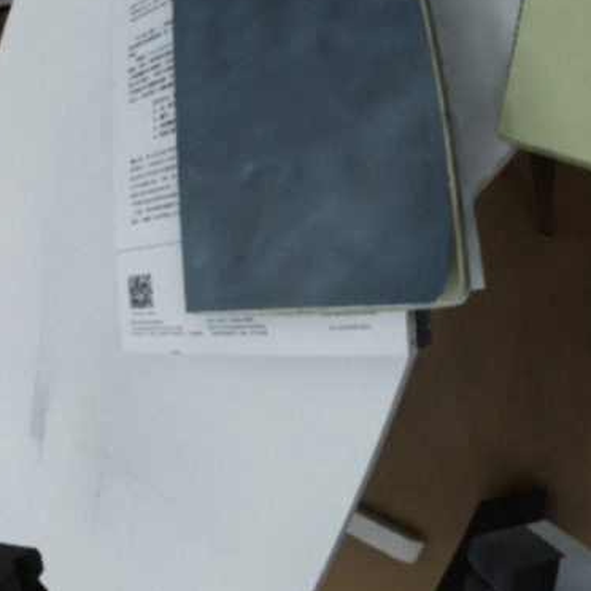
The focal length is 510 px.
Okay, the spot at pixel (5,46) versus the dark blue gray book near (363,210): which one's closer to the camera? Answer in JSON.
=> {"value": "dark blue gray book near (363,210)"}
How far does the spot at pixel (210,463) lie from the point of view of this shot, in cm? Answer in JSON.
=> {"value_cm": 34.8}
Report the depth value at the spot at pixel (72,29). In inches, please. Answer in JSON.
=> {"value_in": 16.7}
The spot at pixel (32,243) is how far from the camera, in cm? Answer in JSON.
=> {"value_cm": 45.4}
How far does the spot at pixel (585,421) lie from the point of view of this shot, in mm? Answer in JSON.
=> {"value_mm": 827}
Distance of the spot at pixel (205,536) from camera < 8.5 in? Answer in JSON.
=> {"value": false}
